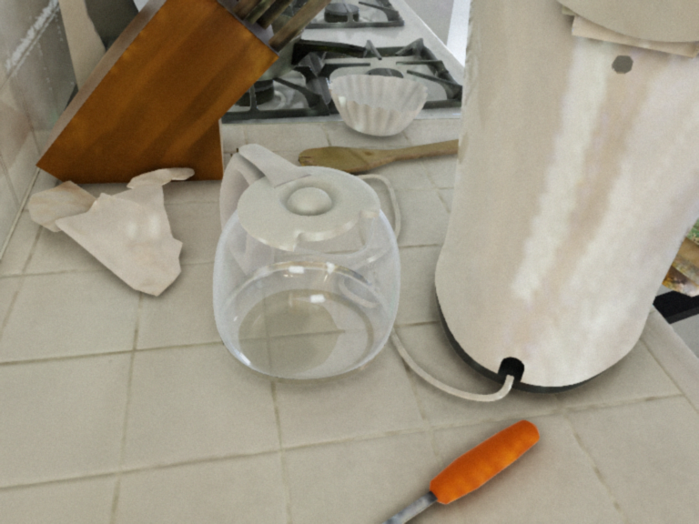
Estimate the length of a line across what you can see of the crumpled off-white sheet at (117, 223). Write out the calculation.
True size ≈ 14.6 cm
Opposite edges: (30, 212), (170, 231)
Size in the image = √((170 − 30)² + (231 − 212)²) = 141 px
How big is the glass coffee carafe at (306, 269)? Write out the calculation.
True size ≈ 16.7 cm
Opposite edges: (297, 384), (316, 166)
Size in the image = √((316 − 297)² + (384 − 166)²) = 219 px
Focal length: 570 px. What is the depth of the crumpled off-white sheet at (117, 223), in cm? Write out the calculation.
Distance = focal length × true size / size in the image = 570 × 14.6 / 141 = 59.0 cm
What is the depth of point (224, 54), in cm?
59.9
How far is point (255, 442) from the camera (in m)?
0.418
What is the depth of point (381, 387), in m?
0.464
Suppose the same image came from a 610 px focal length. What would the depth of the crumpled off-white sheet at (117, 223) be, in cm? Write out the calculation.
Distance = focal length × true size / size in the image = 610 × 14.6 / 141 = 63.2 cm
